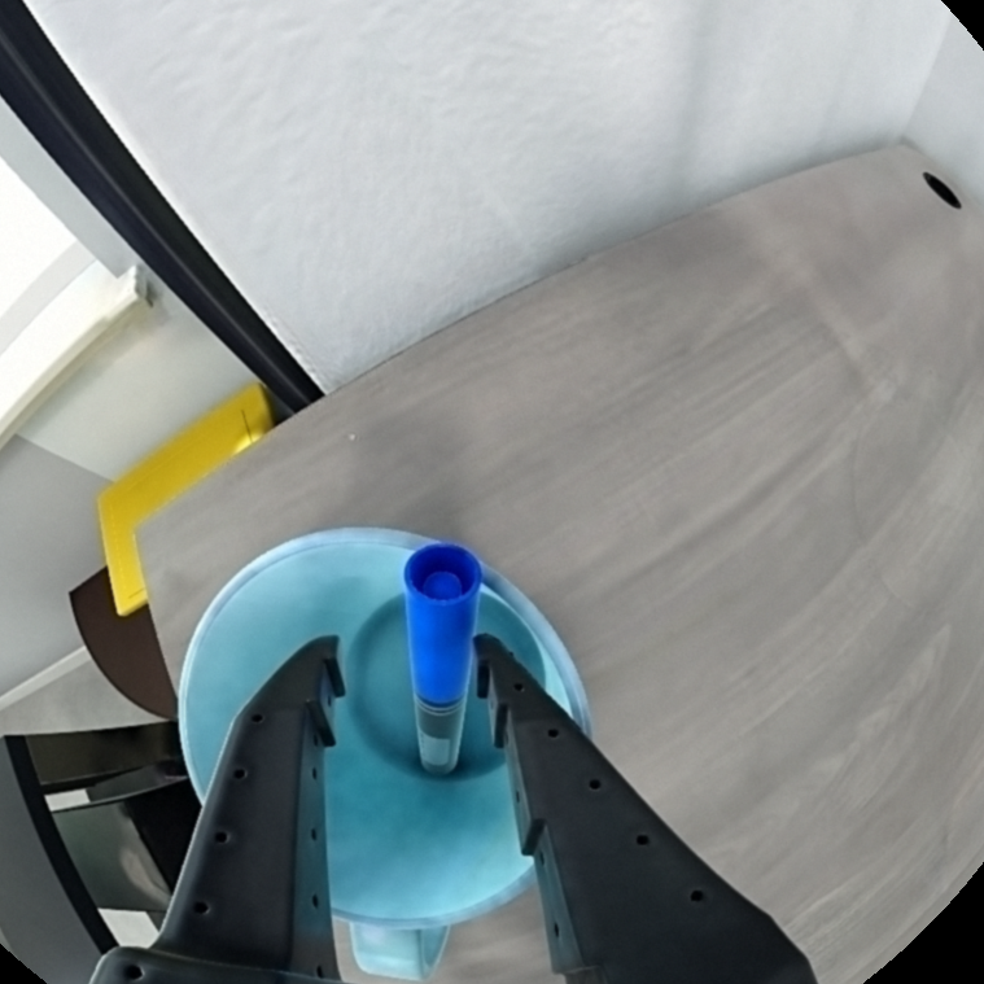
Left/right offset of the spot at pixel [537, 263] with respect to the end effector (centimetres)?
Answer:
Right: 7.9 cm.
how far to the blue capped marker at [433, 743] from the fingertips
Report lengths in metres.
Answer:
0.071 m.
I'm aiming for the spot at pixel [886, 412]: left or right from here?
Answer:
Right.
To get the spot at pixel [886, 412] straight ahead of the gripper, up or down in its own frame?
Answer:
Up.
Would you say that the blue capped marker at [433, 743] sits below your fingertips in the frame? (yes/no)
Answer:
Yes.
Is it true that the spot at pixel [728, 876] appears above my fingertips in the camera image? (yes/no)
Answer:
No.
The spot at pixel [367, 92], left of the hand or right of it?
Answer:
Left.
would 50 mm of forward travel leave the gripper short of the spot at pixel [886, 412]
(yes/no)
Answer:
Yes.
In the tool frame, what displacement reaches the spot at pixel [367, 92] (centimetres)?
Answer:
Left: 1.2 cm, up: 13.5 cm, forward: 11.6 cm.
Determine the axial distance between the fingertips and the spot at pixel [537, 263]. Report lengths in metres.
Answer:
0.227 m.
